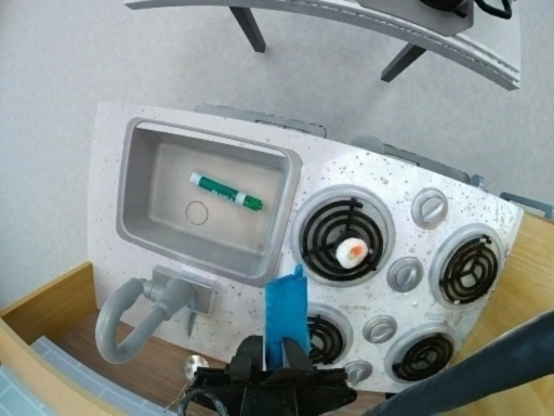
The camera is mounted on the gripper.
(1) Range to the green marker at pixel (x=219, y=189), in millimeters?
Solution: 384mm
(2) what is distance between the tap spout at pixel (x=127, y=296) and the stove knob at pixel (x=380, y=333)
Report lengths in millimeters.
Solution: 329mm
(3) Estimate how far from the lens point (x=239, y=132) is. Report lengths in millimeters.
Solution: 314mm
